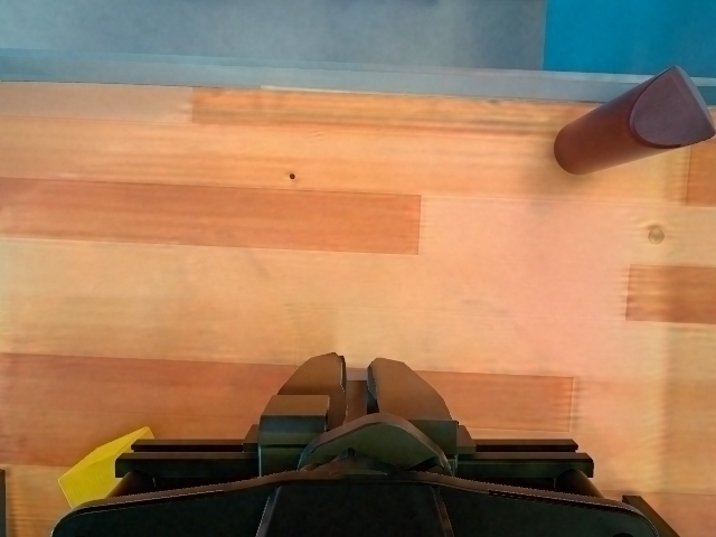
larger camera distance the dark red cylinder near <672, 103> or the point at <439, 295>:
point at <439, 295>
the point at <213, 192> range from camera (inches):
8.7
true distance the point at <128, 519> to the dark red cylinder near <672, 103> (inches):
7.4
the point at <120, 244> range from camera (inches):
8.8
